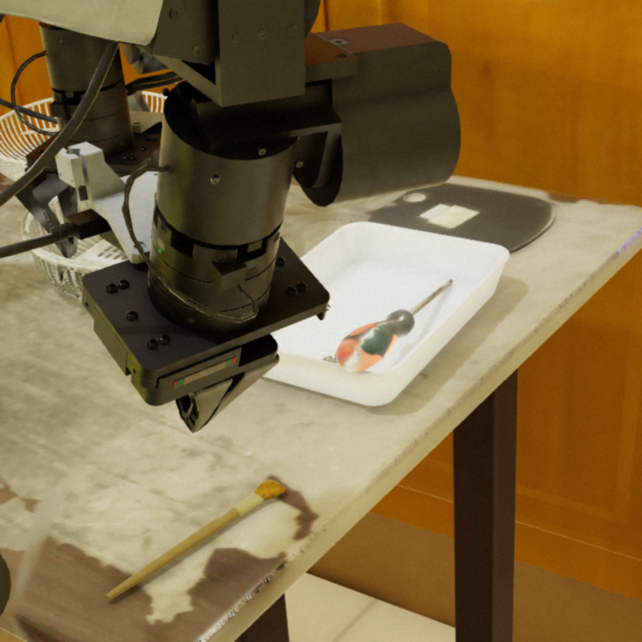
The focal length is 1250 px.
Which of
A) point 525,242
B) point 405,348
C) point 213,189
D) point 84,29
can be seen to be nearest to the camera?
point 84,29

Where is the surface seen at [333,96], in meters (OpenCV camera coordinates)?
(0.005, -0.093, 0.519)

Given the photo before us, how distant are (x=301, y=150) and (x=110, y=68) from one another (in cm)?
45.3

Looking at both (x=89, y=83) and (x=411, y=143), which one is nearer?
(x=411, y=143)

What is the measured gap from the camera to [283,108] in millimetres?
513

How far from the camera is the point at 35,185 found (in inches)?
39.75

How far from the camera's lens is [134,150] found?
3.248 feet

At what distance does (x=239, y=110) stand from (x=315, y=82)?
0.04 meters

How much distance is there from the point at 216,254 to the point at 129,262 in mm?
75

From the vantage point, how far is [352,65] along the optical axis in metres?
0.51

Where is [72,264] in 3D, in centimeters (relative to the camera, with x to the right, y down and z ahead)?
(-19.2, -4.4, 96.8)

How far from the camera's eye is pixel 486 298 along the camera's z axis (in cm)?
97.1

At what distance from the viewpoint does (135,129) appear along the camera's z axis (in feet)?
3.33

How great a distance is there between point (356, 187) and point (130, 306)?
0.12 metres

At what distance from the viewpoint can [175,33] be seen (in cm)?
46.0

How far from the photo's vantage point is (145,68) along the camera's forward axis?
96.9 cm

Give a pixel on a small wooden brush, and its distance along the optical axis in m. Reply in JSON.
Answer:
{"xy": [268, 486], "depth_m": 0.778}

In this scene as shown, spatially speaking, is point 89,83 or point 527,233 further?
point 527,233
